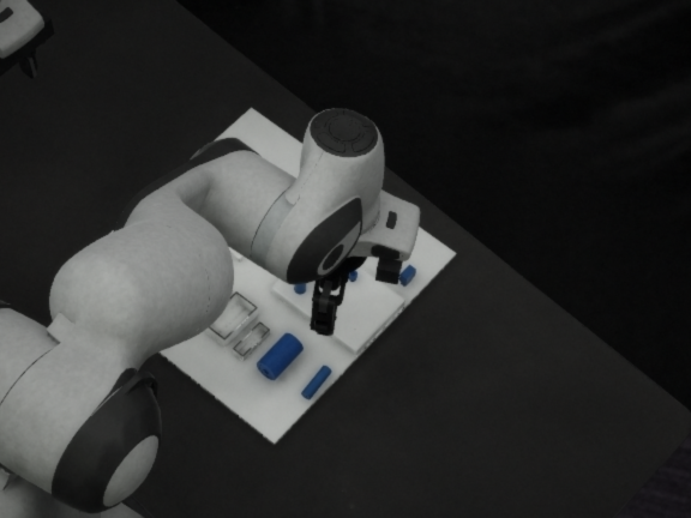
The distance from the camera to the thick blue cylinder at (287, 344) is one hundred ninety-six centimetres.
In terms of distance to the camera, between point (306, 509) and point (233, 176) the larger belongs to point (306, 509).
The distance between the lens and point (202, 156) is one hundred fifty centimetres.
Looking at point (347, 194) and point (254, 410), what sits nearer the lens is point (347, 194).
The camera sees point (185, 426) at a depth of one hundred ninety-four centimetres.
